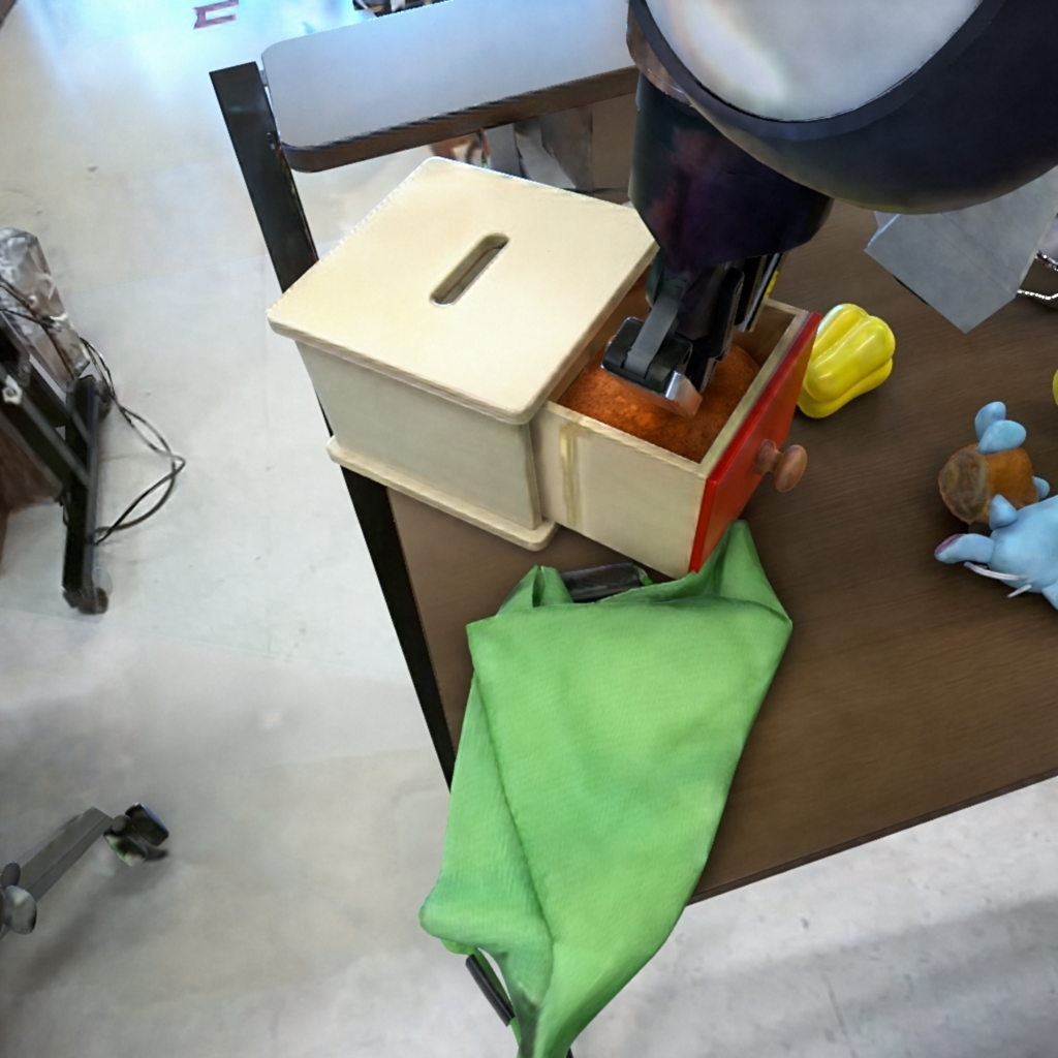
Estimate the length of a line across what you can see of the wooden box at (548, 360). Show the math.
Real size ≈ 18.1 cm
Opposite edges: (474, 525), (619, 204)
Size in the image = sqrt((619 - 474)^2 + (525 - 204)^2) = 352 px
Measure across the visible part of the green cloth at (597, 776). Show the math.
Real size ≈ 11.8 cm
Opposite edges: (463, 726), (718, 821)
Size in the image = sqrt((718 - 463)^2 + (821 - 726)^2) = 272 px
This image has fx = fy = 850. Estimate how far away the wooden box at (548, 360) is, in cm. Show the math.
Distance from the camera = focal length * real size / size in the image = 850 * 18.1 / 352 = 43.7 cm
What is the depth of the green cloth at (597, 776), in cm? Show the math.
Distance from the camera = focal length * real size / size in the image = 850 * 11.8 / 272 = 36.9 cm
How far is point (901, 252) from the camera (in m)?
0.231
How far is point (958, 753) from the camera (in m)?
0.366
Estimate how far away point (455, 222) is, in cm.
44.2
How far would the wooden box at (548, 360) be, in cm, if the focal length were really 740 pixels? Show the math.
Distance from the camera = focal length * real size / size in the image = 740 * 18.1 / 352 = 38.1 cm
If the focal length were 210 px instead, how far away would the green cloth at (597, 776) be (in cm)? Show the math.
Distance from the camera = focal length * real size / size in the image = 210 * 11.8 / 272 = 9.1 cm
